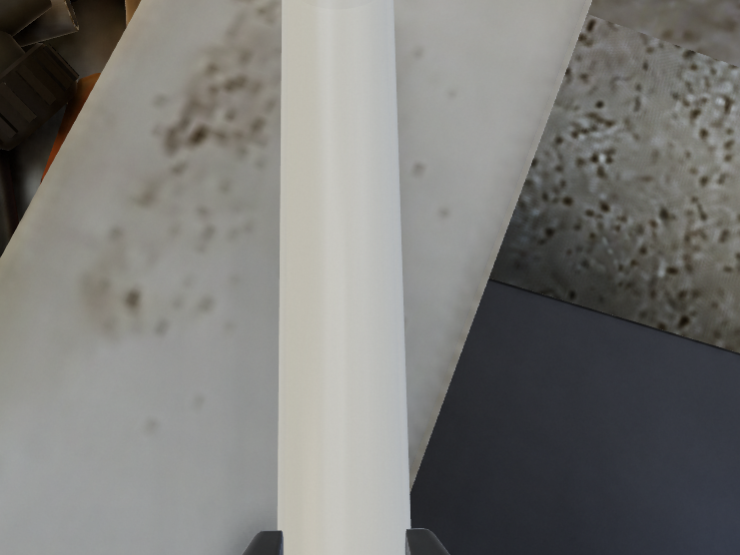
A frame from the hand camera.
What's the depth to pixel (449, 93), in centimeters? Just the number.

13.5

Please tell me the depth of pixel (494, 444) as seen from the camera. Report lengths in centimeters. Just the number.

53.8

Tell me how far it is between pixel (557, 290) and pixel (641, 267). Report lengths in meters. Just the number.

0.084

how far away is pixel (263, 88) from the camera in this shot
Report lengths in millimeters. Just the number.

134

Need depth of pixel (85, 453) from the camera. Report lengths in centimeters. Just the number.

12.0

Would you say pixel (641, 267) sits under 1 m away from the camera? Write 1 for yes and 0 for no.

1

